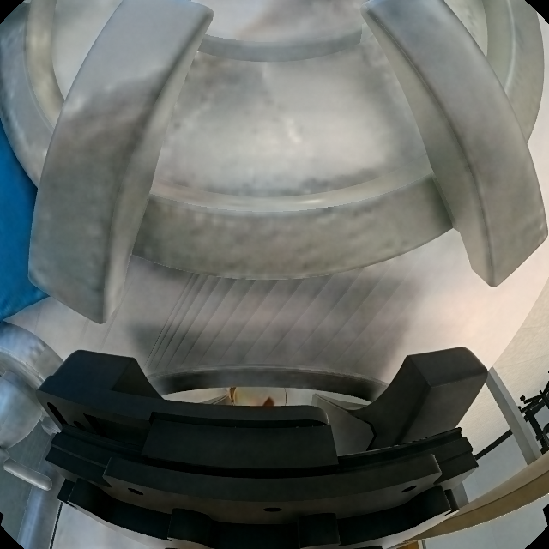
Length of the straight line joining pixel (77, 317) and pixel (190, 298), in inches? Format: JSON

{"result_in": 1.8}

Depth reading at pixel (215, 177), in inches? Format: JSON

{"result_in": 1.8}

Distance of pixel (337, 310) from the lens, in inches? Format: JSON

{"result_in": 2.6}

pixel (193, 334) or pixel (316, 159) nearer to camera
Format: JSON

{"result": "pixel (316, 159)"}

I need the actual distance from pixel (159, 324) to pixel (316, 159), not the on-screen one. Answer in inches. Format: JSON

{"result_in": 2.3}

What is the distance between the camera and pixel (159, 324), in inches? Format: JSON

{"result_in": 2.6}

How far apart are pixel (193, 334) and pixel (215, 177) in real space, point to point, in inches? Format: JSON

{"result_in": 1.7}

